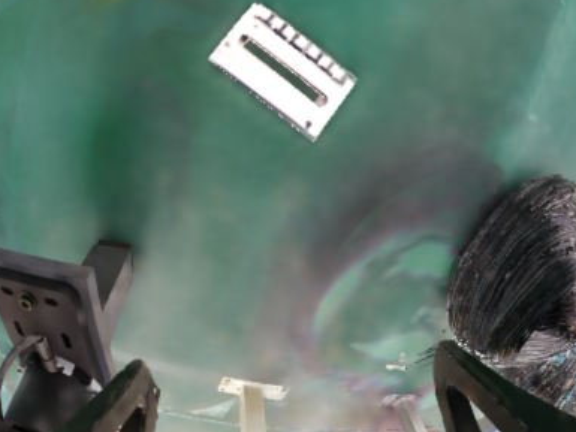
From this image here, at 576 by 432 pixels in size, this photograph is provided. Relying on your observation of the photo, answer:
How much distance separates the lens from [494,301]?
30.8 cm

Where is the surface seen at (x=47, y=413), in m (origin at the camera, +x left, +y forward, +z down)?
(0.154, 0.148, 0.126)

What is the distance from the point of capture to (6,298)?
6.15 inches

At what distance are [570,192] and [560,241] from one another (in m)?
0.087

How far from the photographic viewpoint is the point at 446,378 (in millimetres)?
84

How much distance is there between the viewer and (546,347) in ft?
1.080

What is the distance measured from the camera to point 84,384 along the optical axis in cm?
18.7

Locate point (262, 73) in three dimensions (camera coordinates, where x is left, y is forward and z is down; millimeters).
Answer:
(22, 266, -121)

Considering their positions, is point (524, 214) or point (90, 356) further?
point (524, 214)

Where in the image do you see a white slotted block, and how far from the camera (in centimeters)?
(285,51), 25.8 centimeters

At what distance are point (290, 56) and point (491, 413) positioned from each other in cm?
27.6

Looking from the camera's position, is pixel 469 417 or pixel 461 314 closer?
pixel 469 417

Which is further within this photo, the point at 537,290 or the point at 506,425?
the point at 537,290

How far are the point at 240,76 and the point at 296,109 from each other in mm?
58

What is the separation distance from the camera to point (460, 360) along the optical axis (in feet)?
0.259

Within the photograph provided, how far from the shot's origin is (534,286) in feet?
0.908

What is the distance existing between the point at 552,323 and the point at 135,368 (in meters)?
0.387

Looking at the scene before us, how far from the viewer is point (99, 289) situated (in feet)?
0.883
